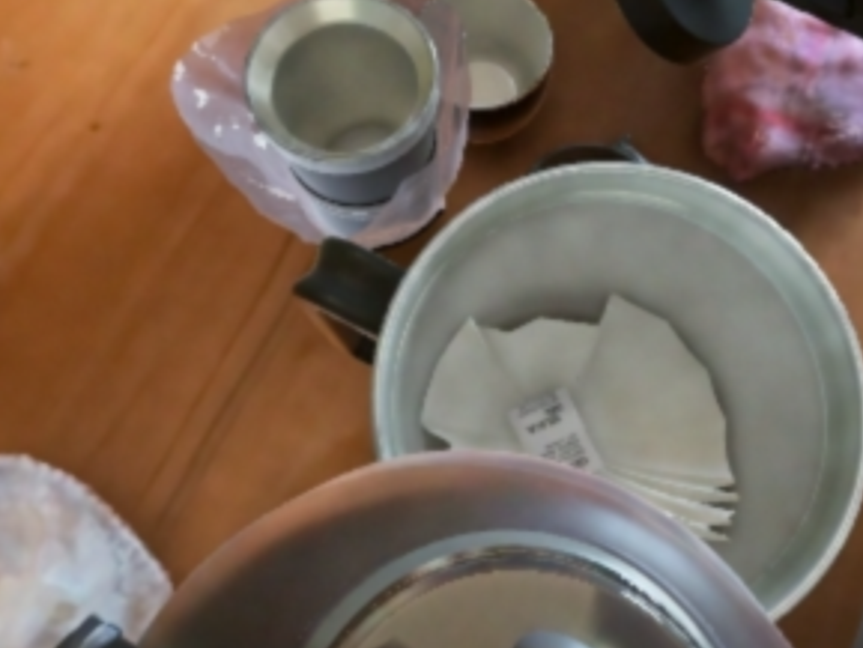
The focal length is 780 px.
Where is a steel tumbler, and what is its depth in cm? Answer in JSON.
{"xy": [309, 114], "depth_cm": 33.0}
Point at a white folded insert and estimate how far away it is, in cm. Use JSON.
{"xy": [616, 365], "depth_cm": 35.4}
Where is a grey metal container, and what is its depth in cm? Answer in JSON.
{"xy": [500, 279], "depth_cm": 29.4}
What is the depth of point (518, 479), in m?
0.13
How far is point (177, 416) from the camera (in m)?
0.40
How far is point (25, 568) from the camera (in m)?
0.31
